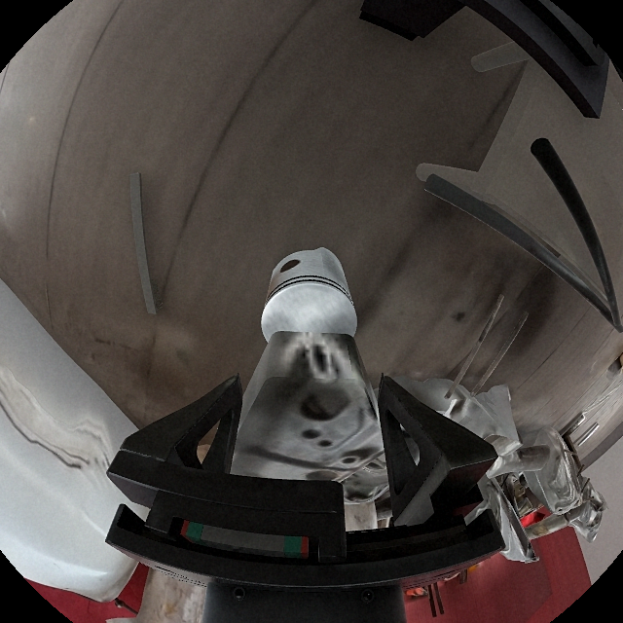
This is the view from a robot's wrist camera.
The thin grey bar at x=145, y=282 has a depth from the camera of 0.22 m.
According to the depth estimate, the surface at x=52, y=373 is 0.23 m from the camera.
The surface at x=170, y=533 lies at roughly 0.04 m from the camera.
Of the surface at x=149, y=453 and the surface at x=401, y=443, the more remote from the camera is the surface at x=401, y=443.
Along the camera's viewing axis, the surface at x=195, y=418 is 0.09 m out.
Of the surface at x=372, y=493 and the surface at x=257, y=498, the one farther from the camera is the surface at x=372, y=493.
